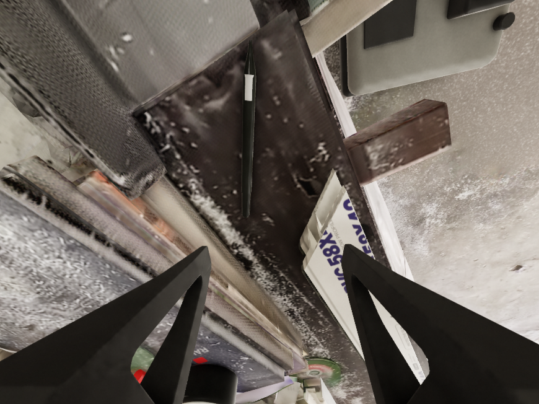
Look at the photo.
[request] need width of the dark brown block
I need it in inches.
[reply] 1.9
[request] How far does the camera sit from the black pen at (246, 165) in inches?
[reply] 6.8
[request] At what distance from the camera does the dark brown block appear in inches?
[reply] 6.9
